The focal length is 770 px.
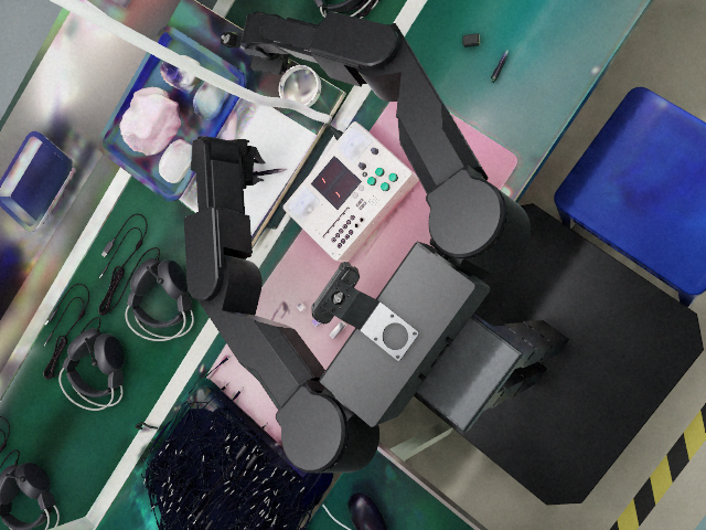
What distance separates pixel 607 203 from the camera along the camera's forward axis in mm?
1746

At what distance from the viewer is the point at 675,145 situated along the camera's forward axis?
1.703m

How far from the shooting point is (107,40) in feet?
6.401

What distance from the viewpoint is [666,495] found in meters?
2.075

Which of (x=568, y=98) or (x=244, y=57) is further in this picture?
(x=244, y=57)

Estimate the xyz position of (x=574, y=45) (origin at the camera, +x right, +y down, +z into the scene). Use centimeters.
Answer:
(44.2, -43.8, 154.0)

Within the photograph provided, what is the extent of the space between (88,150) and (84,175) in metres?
0.062

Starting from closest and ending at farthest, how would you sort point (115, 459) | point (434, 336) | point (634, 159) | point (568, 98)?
point (434, 336) → point (568, 98) → point (634, 159) → point (115, 459)

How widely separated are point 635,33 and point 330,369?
1.547 m

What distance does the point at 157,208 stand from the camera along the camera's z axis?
1870mm

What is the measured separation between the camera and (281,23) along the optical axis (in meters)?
1.419

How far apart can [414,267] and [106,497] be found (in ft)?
3.774

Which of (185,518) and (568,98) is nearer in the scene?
(568,98)

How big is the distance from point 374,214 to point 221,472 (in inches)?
26.11

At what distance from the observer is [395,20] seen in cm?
167.6

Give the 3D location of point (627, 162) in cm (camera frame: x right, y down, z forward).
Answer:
(61.8, -23.0, 173.7)

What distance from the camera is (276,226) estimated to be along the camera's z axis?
68.48 inches

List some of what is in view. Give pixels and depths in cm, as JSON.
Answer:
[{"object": "black headset", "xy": [35, 484], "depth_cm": 187.1}, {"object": "white electronic box", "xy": [361, 198], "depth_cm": 160.3}, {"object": "blue tray", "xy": [31, 177], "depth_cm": 200.5}, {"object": "white curved tube", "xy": [98, 18], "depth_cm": 104.7}]
